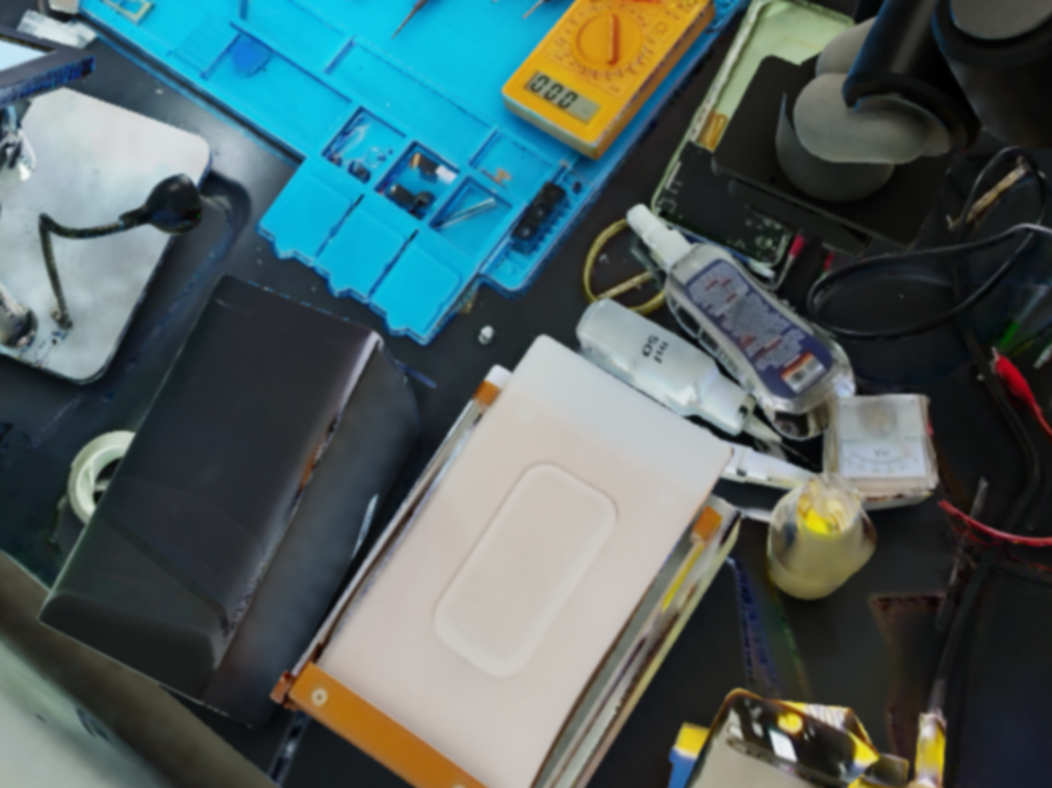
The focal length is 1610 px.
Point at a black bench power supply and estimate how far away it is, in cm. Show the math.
Location: (324, 428)
Edge pixels: (148, 677), (337, 315)
Apparent span = sqrt((337 - 148)**2 + (677 - 315)**2) = 408 px
Actual span ~ 17.8 cm
Distance = focal length * actual span / apparent span = 1610 * 17.8 / 408 = 70.2 cm
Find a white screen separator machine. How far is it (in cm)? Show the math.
Location: (510, 676)
Edge pixels: (404, 779), (641, 392)
Apparent span = sqrt((641 - 404)**2 + (779 - 392)**2) = 454 px
Actual span ~ 21.0 cm
Distance = focal length * actual span / apparent span = 1610 * 21.0 / 454 = 74.5 cm
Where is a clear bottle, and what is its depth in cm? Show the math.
Location: (723, 301)
Edge pixels: (680, 260), (829, 409)
Apparent span = sqrt((829 - 680)**2 + (409 - 260)**2) = 211 px
Actual span ~ 11.2 cm
Distance = focal length * actual span / apparent span = 1610 * 11.2 / 211 = 85.5 cm
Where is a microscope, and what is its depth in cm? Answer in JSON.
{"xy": [31, 290], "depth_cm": 90.3}
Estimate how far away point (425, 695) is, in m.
0.73
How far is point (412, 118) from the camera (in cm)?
94.3
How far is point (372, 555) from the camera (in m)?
0.78
